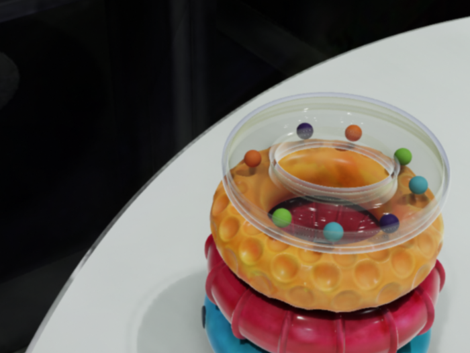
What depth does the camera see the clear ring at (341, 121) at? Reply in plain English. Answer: 28.8 cm or so.
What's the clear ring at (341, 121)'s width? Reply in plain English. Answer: Close to 8.0 cm.
